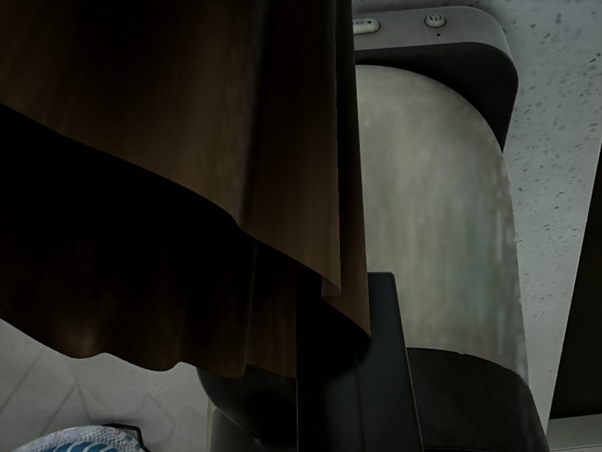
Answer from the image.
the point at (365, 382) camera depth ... 8 cm
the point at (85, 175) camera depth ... 15 cm
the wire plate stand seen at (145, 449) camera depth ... 72 cm
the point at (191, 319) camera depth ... 14 cm
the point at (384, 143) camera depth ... 28 cm
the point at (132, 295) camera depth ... 15 cm
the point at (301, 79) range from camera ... 7 cm
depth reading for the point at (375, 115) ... 29 cm
